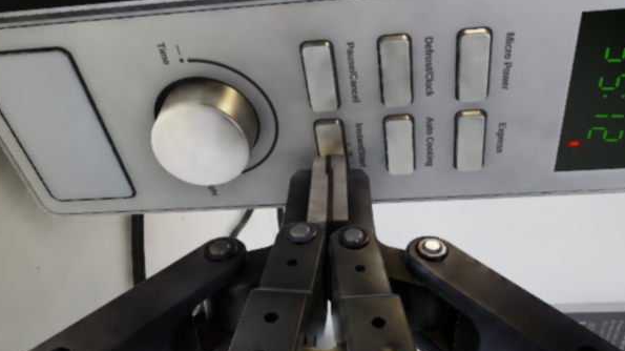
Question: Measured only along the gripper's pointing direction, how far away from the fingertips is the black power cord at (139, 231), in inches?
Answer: 3.3 in

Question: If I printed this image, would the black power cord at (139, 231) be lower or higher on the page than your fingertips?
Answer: Lower

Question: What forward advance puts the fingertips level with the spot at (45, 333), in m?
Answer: 0.007 m

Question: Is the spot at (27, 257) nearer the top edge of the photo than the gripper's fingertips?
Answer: No

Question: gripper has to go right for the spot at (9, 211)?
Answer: No

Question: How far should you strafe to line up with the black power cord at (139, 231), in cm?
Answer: Left: 10.6 cm

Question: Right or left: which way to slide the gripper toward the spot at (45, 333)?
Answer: Left

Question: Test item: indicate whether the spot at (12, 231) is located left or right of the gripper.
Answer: Left

